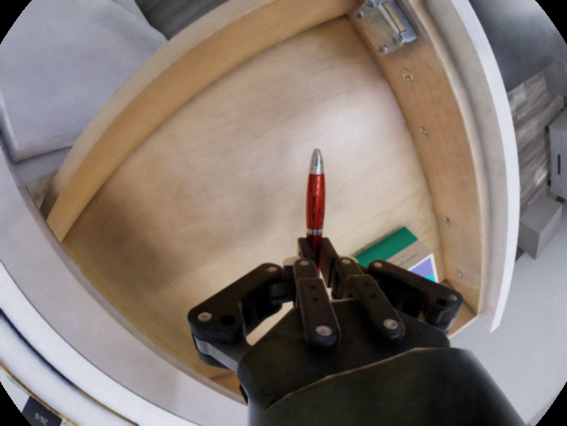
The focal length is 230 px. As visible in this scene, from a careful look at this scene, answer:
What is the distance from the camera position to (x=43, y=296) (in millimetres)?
69

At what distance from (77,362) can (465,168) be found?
0.994ft

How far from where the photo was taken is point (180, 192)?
0.667 feet

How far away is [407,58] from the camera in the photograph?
12.1 cm

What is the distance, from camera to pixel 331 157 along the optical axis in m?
0.197

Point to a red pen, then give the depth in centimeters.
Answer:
[312,226], 15.1 centimeters

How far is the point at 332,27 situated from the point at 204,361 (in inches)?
9.85

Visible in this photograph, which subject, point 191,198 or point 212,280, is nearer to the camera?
point 191,198

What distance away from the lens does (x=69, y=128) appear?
5.07 inches

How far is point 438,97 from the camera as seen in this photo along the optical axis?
0.391 ft

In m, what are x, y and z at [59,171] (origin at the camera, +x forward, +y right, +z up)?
(0.106, -0.163, 0.030)

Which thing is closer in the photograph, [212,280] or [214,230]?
[214,230]

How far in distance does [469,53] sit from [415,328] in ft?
0.491

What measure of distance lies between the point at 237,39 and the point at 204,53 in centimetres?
2.4

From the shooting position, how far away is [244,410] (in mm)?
156

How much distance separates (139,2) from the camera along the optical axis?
55.9 cm

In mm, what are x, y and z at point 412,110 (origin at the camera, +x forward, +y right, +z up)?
(162, 112, 89)
